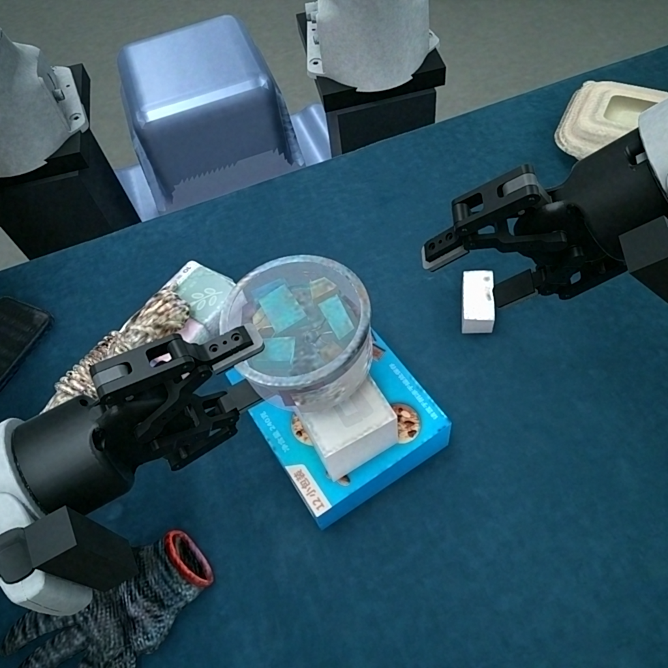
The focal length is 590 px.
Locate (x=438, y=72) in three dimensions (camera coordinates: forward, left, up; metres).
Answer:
(0.796, -0.141, 0.353)

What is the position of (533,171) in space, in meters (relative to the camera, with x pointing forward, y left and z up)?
(0.375, -0.127, 0.103)

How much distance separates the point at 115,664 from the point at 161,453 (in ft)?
0.621

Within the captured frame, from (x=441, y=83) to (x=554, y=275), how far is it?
18.67 inches

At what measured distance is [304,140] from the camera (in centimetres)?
131.2

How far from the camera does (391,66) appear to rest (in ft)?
2.526

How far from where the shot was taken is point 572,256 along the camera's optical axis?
0.417 m

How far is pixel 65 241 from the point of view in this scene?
891mm

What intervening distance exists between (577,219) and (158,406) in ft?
0.993

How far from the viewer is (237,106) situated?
32.61 inches

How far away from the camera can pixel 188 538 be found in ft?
1.709

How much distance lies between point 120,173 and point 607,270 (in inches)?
44.84

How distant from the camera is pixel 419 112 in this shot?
0.833 m

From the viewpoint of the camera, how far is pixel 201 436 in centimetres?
43.1

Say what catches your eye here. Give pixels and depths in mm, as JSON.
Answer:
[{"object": "small white box", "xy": [481, 291], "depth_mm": 596}]

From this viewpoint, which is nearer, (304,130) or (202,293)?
(202,293)

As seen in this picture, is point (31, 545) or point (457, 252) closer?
point (31, 545)

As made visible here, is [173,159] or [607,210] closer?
[607,210]
